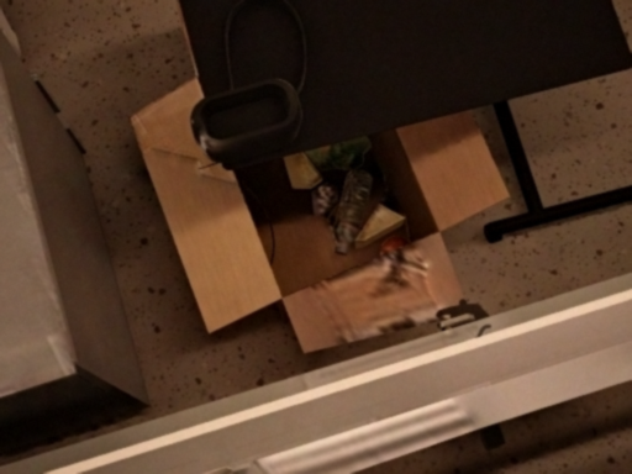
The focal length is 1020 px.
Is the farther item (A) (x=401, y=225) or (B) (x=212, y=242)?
(A) (x=401, y=225)

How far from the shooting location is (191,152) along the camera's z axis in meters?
2.08

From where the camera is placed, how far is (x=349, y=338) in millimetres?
2004

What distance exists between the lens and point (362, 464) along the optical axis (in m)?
1.41

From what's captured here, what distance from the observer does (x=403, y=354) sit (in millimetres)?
1847

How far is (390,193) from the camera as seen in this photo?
7.671 ft

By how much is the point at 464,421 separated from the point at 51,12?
5.096 ft

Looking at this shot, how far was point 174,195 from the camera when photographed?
209.1cm

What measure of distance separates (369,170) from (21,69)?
2.903ft

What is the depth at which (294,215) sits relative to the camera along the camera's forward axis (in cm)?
233.5

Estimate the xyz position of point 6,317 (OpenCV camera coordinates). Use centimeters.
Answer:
(-42.7, 11.2, 140.4)

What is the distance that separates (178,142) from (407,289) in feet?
1.83

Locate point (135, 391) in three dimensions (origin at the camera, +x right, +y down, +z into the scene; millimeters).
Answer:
(-353, 302, 1983)

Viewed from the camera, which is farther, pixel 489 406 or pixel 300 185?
pixel 300 185

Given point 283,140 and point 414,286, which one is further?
point 414,286

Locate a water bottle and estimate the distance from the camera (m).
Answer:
(357, 178), 2.296 m

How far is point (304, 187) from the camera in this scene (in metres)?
2.33

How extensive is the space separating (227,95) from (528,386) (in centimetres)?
64.2

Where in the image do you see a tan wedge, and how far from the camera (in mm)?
(301, 164), 2338 mm
